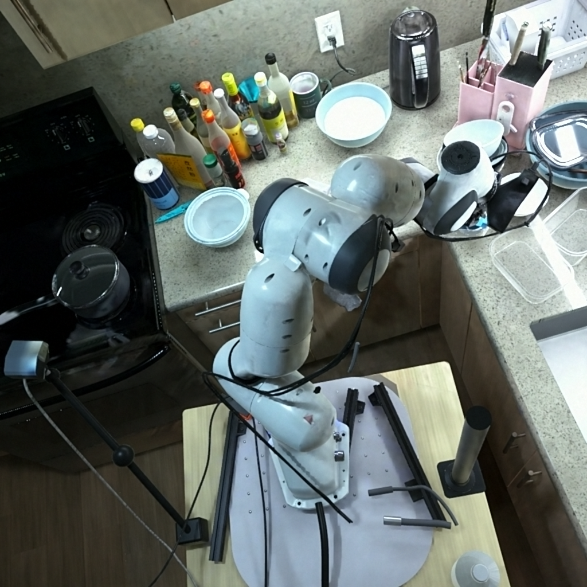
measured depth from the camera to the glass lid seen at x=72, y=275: 150 centimetres
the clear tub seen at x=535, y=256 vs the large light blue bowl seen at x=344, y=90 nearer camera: the clear tub
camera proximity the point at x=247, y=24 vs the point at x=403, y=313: the point at x=247, y=24
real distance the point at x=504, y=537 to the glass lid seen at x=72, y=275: 162 centimetres
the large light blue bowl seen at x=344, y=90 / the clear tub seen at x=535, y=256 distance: 74 centimetres
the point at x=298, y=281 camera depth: 79 centimetres
